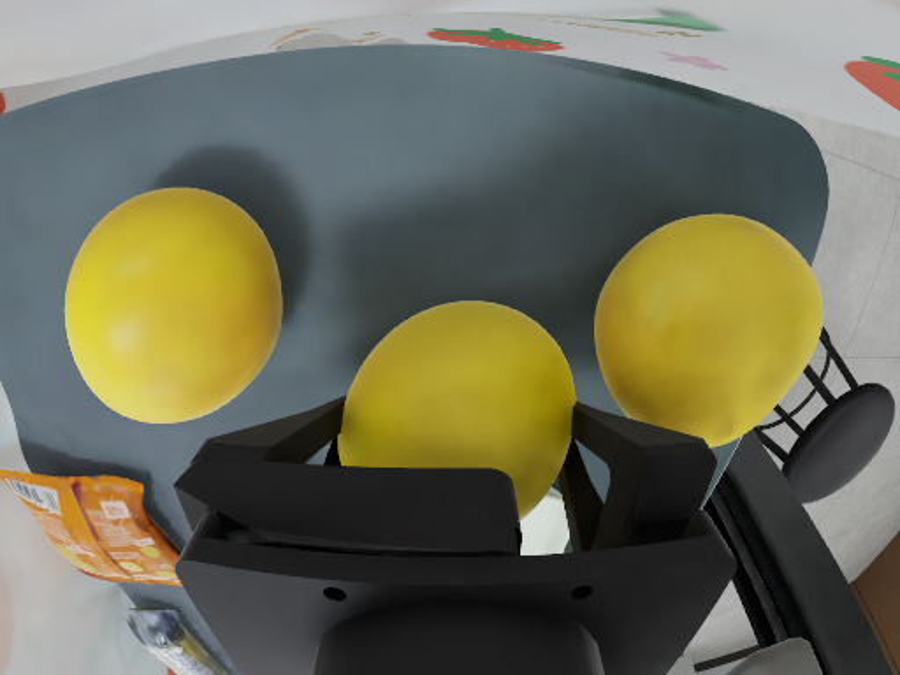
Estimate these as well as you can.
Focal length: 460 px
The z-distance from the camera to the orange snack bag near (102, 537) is 240 mm.
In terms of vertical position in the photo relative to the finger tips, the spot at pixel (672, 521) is further down.
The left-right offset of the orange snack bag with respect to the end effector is 244 mm to the left.
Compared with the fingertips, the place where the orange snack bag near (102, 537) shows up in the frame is lower.
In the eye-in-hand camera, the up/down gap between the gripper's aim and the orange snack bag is 131 mm down.
